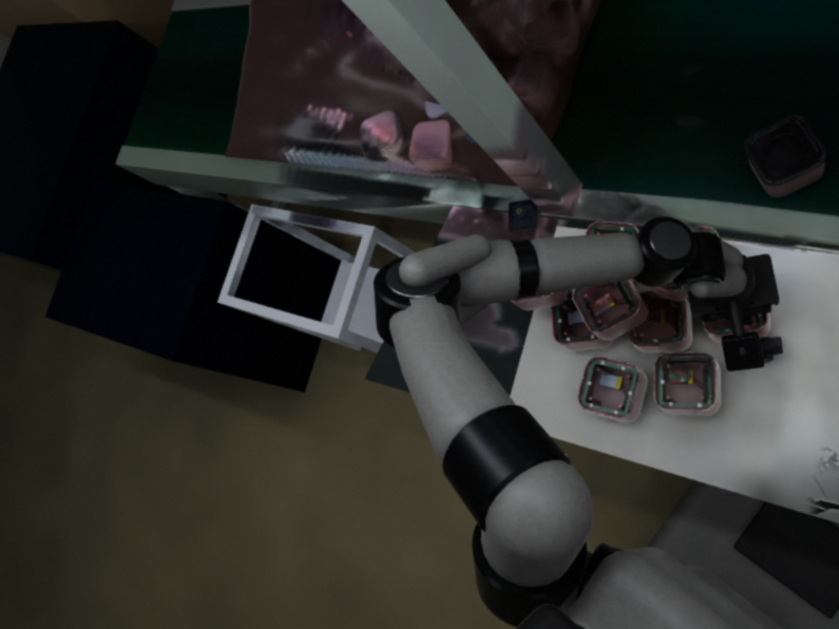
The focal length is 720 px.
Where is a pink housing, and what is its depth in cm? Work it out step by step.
Pixel: (624, 386)
Edges: (581, 381), (643, 396)
Size in pixels = √((643 - 581)² + (396 - 381)²) = 64 px
Physical size ≈ 9.2 cm
Distance = focal length × physical size / size in pixels = 720 × 9.2 / 64 = 103.5 cm
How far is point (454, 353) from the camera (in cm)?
63.3
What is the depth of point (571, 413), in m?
1.127
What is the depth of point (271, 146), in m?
1.574
